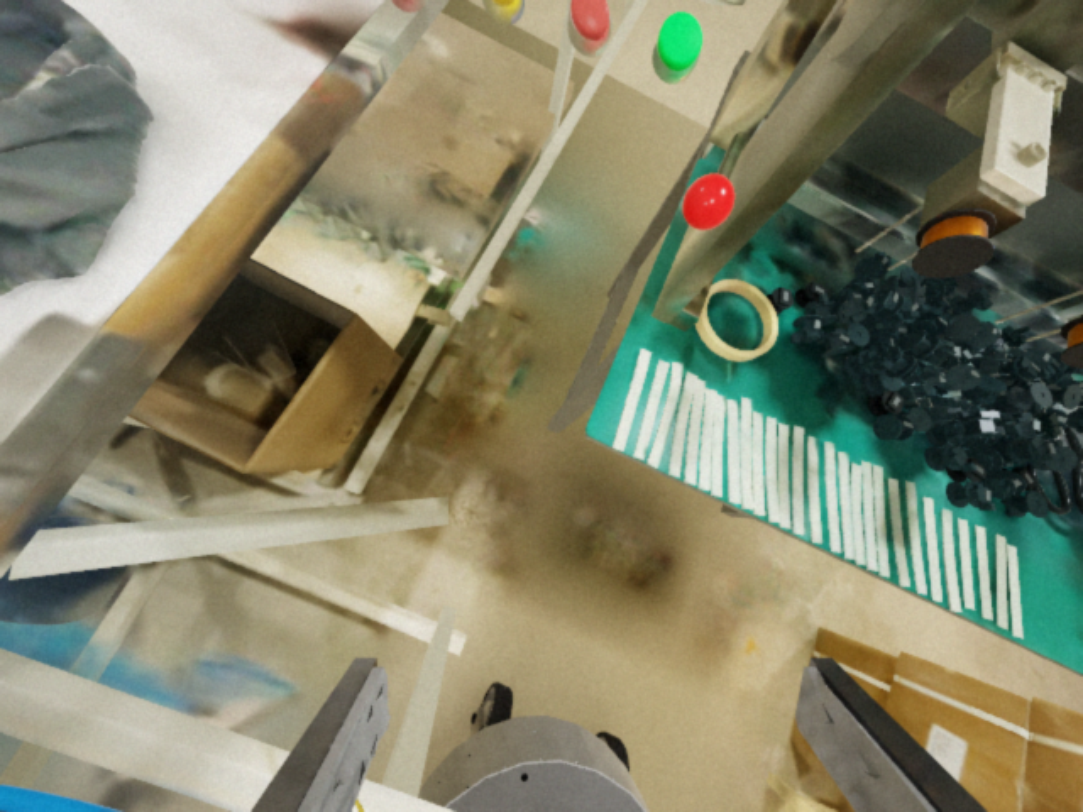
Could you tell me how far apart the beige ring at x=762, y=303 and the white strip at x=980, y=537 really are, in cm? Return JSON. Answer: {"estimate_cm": 37.6}
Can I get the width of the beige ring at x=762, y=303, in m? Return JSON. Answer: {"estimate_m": 0.096}
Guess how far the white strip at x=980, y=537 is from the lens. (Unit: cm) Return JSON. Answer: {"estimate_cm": 43.1}
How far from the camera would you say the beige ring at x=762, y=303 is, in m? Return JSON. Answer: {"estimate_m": 0.450}
